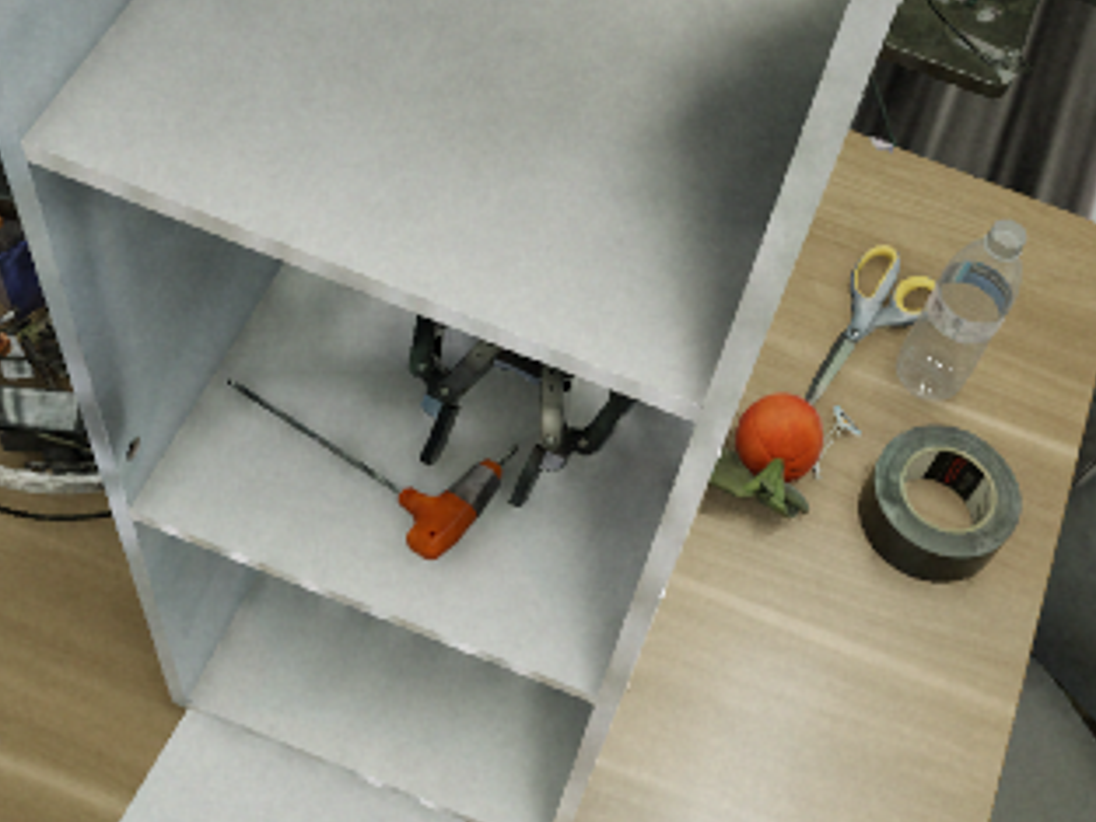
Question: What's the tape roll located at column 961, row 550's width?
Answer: Approx. 0.4 feet.

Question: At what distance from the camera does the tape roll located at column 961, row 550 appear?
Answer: Approx. 4.0 feet.

